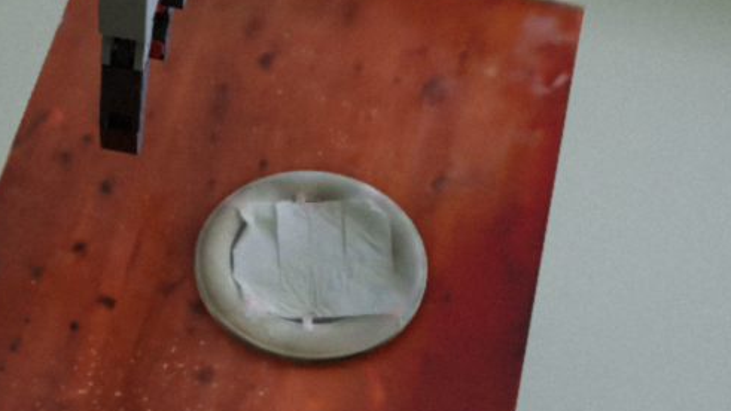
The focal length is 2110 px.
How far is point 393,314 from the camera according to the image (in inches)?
84.40

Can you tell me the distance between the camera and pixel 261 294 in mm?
2152

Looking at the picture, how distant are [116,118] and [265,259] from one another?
0.228m

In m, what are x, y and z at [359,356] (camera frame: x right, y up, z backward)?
(-0.006, -0.152, -2.129)

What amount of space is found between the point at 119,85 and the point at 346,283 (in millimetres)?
327

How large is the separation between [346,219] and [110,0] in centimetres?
41.9

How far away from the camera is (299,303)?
2149 mm

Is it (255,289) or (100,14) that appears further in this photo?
(255,289)

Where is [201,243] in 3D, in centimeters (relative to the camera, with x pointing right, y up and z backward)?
(-17.0, -3.9, -218.6)

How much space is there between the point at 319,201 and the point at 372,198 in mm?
57

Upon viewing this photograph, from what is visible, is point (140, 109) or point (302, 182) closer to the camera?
point (140, 109)

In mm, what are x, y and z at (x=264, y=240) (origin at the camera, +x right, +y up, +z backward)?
(-105, -36, -2194)

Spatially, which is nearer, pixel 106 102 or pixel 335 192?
pixel 106 102

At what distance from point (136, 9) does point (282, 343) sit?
39.1 cm

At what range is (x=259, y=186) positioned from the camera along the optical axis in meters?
2.232

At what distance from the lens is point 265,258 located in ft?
7.152

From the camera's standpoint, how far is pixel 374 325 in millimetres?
2134

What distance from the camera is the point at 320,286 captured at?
216.3 cm

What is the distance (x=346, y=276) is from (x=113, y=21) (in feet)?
1.308

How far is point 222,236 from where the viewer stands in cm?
218.9

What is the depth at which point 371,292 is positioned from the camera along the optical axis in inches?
85.16
